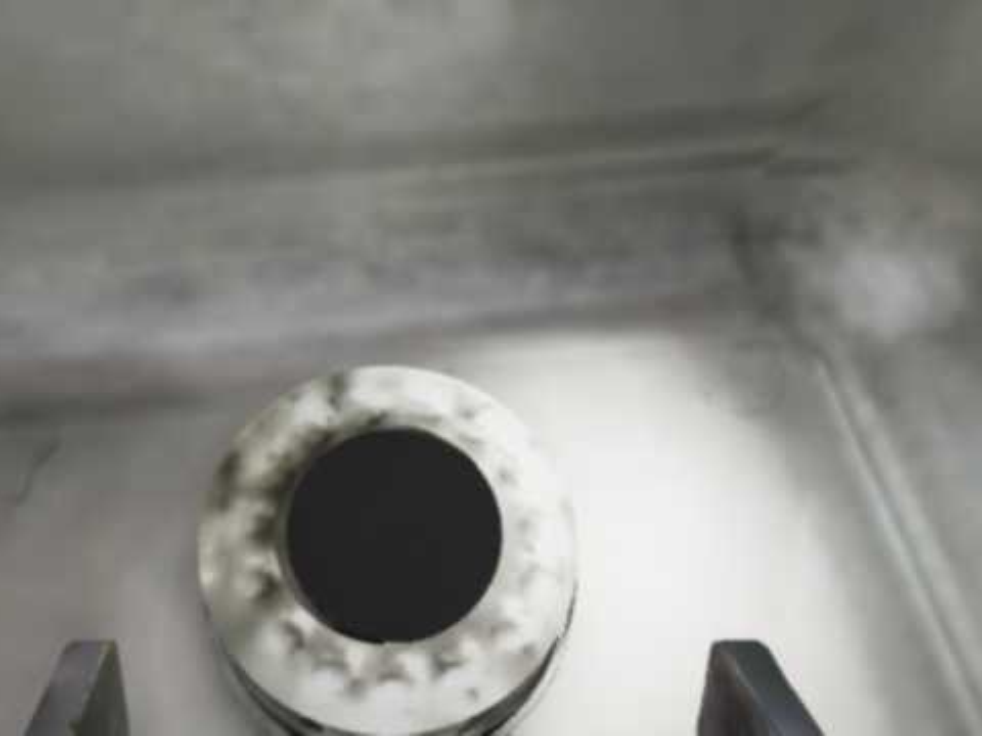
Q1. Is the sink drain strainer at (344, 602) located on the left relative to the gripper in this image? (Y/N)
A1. Y

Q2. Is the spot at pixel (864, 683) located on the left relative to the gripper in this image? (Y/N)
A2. N

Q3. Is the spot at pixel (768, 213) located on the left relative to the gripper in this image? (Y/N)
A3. N

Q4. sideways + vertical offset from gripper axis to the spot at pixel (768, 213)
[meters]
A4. It's 0.097 meters to the right and 0.043 meters up.

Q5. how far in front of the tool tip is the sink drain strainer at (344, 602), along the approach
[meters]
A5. About 0.018 meters, forward only.

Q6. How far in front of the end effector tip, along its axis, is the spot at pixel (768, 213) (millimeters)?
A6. 113 millimeters ahead.

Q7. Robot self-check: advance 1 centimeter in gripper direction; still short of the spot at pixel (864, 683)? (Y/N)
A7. Y

